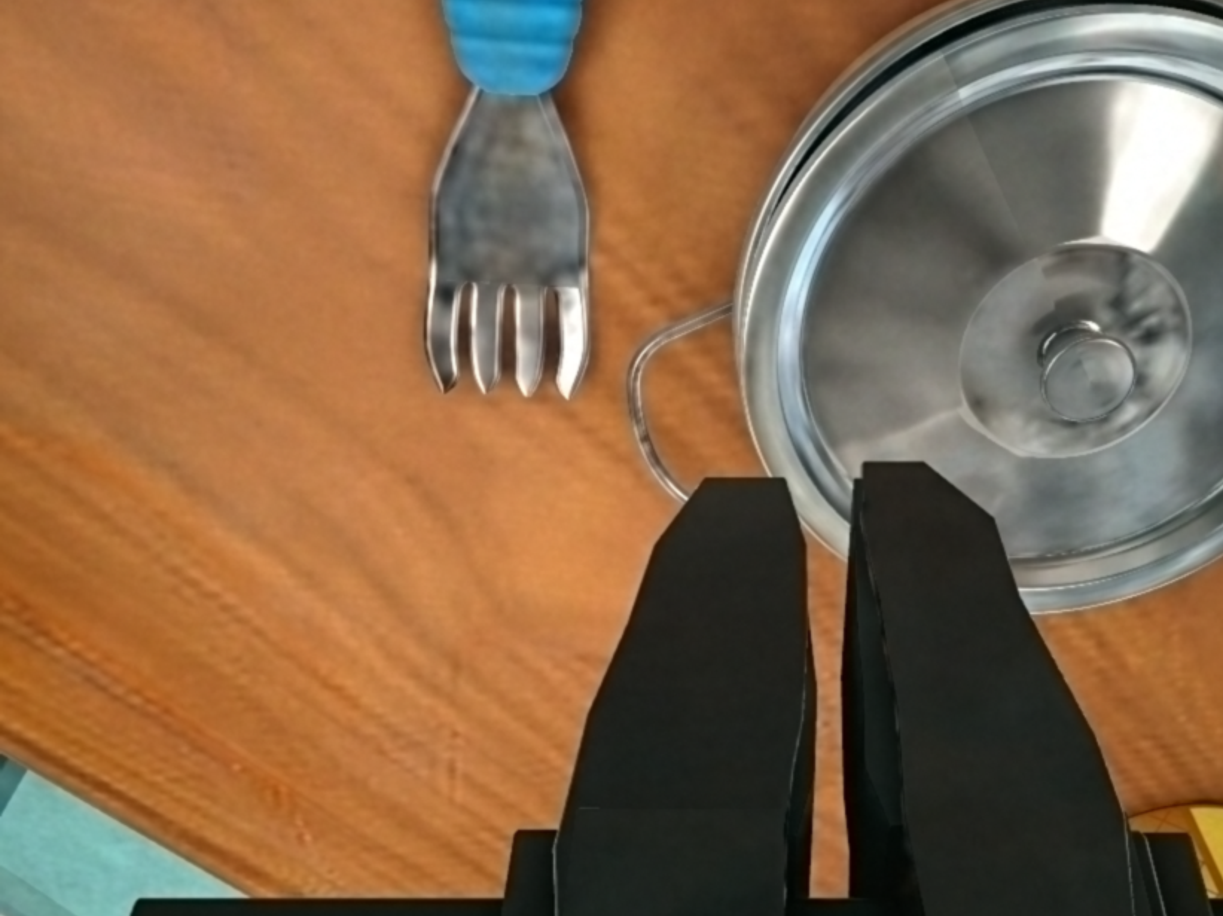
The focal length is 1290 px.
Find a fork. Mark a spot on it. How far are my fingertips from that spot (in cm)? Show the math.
Where the fingertips would meet: at (821, 556), depth ≈ 12.1 cm
Fork: at (476, 210), depth ≈ 20.6 cm
Forward = object depth - fingertip depth = 20.6 - 12.1 = 8.5 cm
Right of the fingertips ≈ -5.1 cm
Down from the fingertips ≈ -4.8 cm
Total distance = sqrt(forward^2 + right^2 + down^2) = sqrt(8.5^2 + (-5.1)^2 + (-4.8)^2) = 11.0 cm
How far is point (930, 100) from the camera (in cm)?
17.3
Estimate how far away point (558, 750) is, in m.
0.27
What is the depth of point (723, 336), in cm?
22.4
